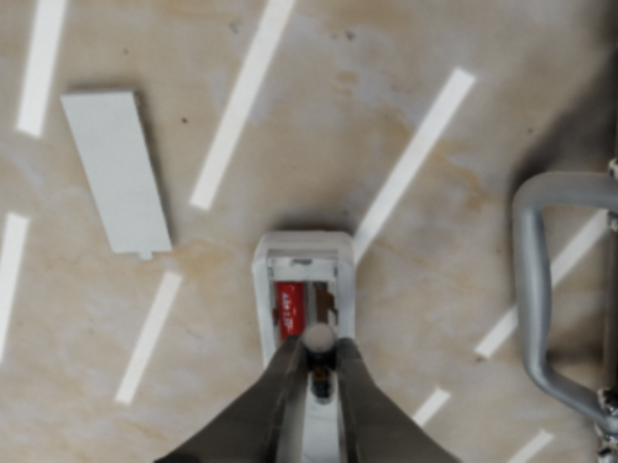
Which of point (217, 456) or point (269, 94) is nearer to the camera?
point (217, 456)

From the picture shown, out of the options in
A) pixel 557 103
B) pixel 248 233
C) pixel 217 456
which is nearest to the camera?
pixel 217 456

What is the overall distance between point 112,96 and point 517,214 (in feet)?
0.465

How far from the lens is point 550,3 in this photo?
0.130m

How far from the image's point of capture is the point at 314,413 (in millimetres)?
187

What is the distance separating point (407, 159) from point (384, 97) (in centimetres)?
2.3

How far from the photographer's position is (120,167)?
0.511ft

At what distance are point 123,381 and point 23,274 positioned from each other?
6.7cm

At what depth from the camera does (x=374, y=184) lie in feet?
0.523

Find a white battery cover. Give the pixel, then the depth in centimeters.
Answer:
(90, 120), 14.8 centimeters

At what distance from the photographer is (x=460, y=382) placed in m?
0.205

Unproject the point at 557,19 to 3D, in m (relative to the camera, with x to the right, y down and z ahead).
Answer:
(0.075, -0.064, 0.132)

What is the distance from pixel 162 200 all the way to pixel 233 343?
0.238 feet

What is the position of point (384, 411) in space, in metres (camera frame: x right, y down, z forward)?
(0.015, 0.036, 0.087)

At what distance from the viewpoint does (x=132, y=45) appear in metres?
0.141

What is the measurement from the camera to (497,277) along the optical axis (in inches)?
6.93

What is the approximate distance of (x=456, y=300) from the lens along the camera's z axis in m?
0.182

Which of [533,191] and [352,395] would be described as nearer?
[352,395]
